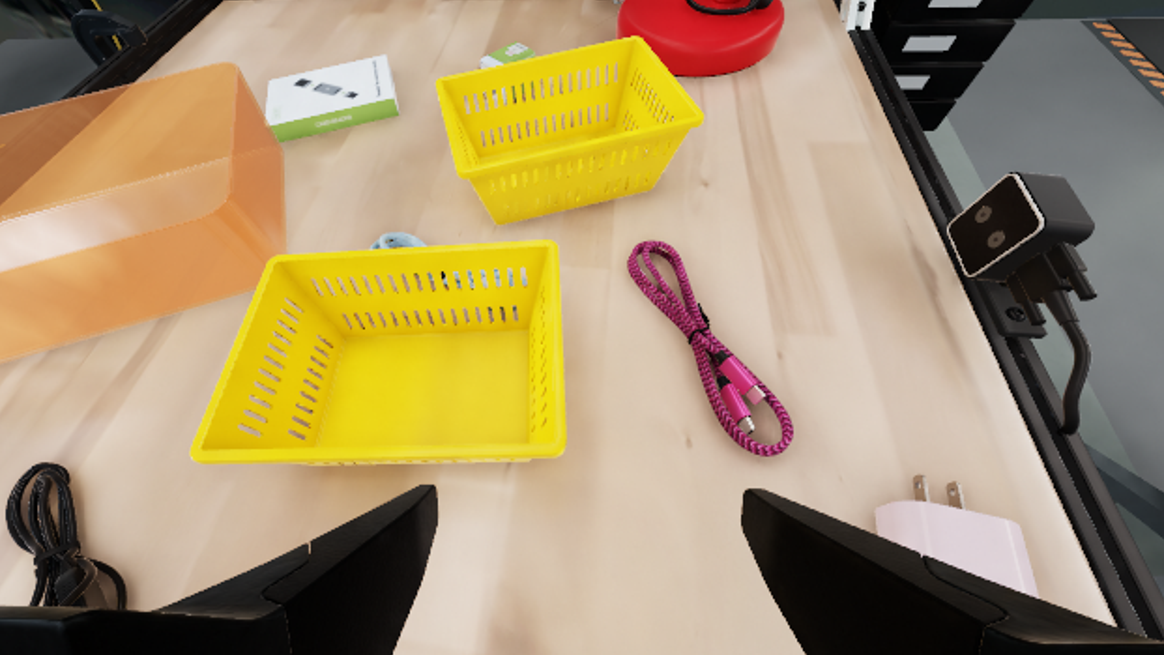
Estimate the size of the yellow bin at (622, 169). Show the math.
Real span: about 15.2 cm
Edges: (452, 155), (692, 100)
Span in the image = sqrt((692 - 452)^2 + (155 - 100)^2) = 246 px
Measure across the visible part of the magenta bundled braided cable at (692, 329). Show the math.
Real span: about 15.0 cm
Edges: (635, 245), (779, 454)
Span in the image = sqrt((779 - 635)^2 + (454 - 245)^2) = 254 px
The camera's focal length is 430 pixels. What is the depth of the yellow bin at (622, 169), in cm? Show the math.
Distance = focal length * real span / span in the image = 430 * 15.2 / 246 = 26.6 cm
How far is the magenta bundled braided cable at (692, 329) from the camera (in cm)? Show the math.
Distance = focal length * real span / span in the image = 430 * 15.0 / 254 = 25.4 cm
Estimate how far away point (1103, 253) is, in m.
1.199
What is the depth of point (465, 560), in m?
0.199
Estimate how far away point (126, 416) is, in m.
0.254
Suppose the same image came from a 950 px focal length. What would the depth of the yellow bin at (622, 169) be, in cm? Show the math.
Distance = focal length * real span / span in the image = 950 * 15.2 / 246 = 58.7 cm
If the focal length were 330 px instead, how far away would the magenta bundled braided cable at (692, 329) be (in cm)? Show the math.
Distance = focal length * real span / span in the image = 330 * 15.0 / 254 = 19.5 cm
